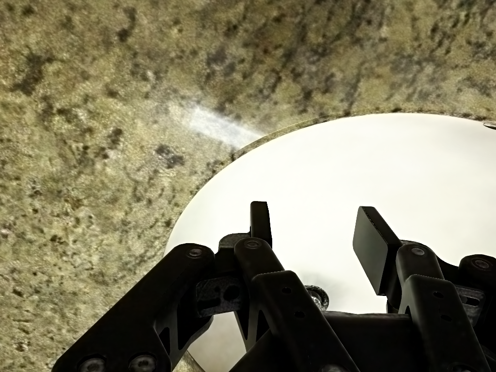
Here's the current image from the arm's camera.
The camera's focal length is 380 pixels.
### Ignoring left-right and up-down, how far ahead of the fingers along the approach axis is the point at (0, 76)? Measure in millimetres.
Close to 91 millimetres.

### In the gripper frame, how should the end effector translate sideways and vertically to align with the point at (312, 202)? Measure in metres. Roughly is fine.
The alignment correction needed for the point at (312, 202) in the end effector's frame is 0.05 metres to the right and 0.10 metres down.

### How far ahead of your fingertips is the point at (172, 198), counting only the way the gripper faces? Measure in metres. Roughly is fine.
0.09 metres in the pointing direction.

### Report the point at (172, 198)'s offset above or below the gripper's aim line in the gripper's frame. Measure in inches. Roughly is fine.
The up/down move of the end effector in its own frame that lines it up with the point at (172, 198) is 1 inch down.

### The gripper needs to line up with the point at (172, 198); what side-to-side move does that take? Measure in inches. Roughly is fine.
Looks like 3 inches to the left.

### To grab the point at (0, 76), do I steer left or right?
For the point at (0, 76), it's left.

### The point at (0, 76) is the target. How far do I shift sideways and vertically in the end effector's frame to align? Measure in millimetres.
Move the gripper 184 millimetres to the left and 56 millimetres up.

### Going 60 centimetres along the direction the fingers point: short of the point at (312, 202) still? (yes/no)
No.

